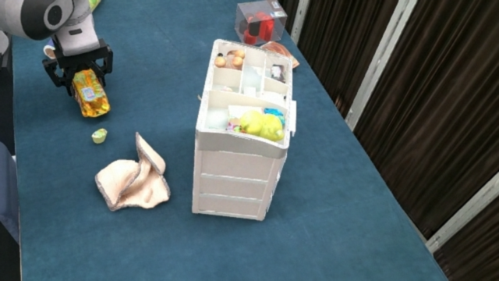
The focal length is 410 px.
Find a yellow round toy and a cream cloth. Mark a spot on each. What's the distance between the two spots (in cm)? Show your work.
Yellow round toy: pixel (272, 129), depth ≈ 60.2 cm
Cream cloth: pixel (120, 179), depth ≈ 75.5 cm
Offset in the image plane ≈ 28.4 cm
Depth offset = 75.5 - 60.2 = 15.3 cm
Distance = sqrt(offset in the image plane^2 + depth offset^2) = sqrt(28.4^2 + 15.3^2) = 32.3 cm
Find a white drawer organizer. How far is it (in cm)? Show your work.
Position in the image: (242, 186)
Edge pixels: (234, 216), (254, 46)
Size in pixels = sqrt((254 - 234)^2 + (216 - 46)^2) = 171 px
Actual size ≈ 31.3 cm
Distance from the camera = focal length * actual size / size in pixels = 410 * 31.3 / 171 = 75.0 cm
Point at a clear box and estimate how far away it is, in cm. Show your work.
Position in the image: (265, 15)
Edge pixels: (234, 25), (286, 19)
Size in pixels = sqrt((286 - 234)^2 + (25 - 19)^2) = 52 px
Actual size ≈ 14.3 cm
Distance from the camera = focal length * actual size / size in pixels = 410 * 14.3 / 52 = 112.8 cm
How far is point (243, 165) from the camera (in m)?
0.65
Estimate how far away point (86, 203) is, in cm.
76.4
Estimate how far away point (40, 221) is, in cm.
73.2
